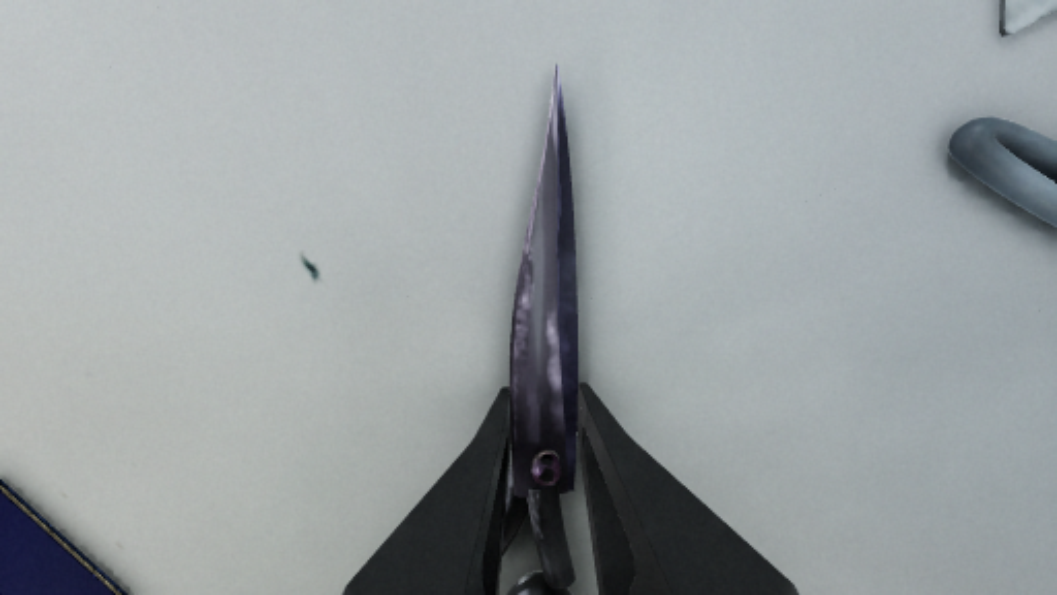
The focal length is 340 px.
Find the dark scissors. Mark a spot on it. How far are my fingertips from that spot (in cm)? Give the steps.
Where the fingertips would meet: pixel (543, 398), depth ≈ 12.5 cm
Dark scissors: pixel (554, 372), depth ≈ 11.9 cm
Ahead = object depth − fingertip depth = 11.9 − 12.5 = -0.6 cm
Right of the fingertips ≈ 0.4 cm
Down from the fingertips ≈ -1.0 cm
Distance = √(ahead² + right² + down²) = √((-0.6)² + 0.4² + (-1.0)²) = 1.2 cm
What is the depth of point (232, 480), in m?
0.135
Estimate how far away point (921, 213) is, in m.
0.120
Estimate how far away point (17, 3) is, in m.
0.111
